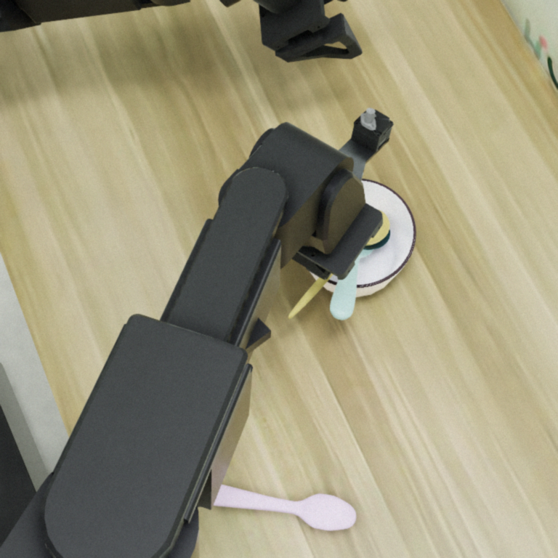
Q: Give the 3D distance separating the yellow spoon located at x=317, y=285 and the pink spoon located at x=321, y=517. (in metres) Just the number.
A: 0.209
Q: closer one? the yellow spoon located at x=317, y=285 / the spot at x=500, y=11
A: yellow spoon located at x=317, y=285
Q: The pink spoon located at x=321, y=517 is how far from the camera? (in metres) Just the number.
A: 1.008
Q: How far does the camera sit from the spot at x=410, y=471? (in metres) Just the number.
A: 1.034
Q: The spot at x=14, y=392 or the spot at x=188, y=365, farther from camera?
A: spot at x=14, y=392
